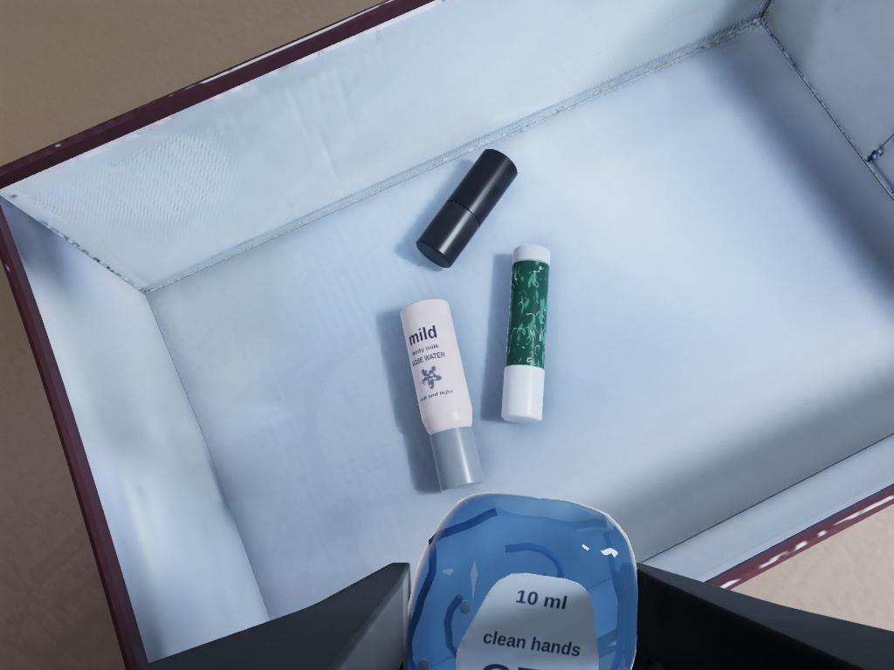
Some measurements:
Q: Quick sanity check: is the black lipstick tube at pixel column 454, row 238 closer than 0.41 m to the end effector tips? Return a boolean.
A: true
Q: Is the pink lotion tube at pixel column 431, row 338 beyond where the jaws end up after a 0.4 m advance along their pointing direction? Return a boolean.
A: false
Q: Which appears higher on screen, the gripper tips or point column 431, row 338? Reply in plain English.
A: Point column 431, row 338 is higher in the frame.
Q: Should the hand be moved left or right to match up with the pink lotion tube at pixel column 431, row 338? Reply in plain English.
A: It's left for the pink lotion tube at pixel column 431, row 338.
